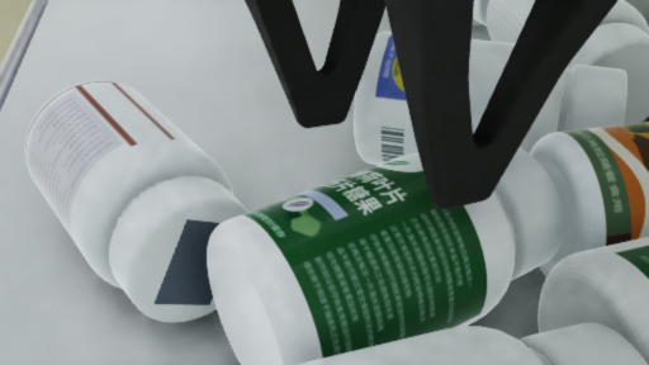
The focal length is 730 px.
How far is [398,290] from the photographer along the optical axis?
0.168 m

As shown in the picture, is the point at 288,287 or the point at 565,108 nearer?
the point at 288,287

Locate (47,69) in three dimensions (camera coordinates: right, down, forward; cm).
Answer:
(-13.8, -5.7, 36.3)

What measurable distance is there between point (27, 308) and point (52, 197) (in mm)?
35

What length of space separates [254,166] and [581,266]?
0.150 metres

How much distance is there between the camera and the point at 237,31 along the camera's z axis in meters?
0.398

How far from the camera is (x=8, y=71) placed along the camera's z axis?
373mm

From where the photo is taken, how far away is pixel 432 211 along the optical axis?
177 millimetres

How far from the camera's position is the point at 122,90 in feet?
0.788

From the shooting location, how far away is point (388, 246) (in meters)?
0.169

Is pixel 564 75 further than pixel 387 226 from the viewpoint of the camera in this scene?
Yes

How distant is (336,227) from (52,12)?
328mm

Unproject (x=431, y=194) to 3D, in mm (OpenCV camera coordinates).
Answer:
(23, 3, 156)

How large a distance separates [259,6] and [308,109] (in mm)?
32

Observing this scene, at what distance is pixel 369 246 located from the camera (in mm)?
168

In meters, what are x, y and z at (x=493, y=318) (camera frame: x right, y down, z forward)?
(0.049, 0.040, 0.211)

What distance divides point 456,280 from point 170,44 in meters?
0.256

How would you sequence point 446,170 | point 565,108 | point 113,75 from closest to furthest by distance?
point 446,170 → point 565,108 → point 113,75

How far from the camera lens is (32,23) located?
0.428m

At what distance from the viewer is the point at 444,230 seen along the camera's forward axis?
6.92 inches

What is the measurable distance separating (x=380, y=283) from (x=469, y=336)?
0.099 ft

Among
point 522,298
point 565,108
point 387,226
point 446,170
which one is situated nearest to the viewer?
point 446,170

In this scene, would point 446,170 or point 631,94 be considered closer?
point 446,170
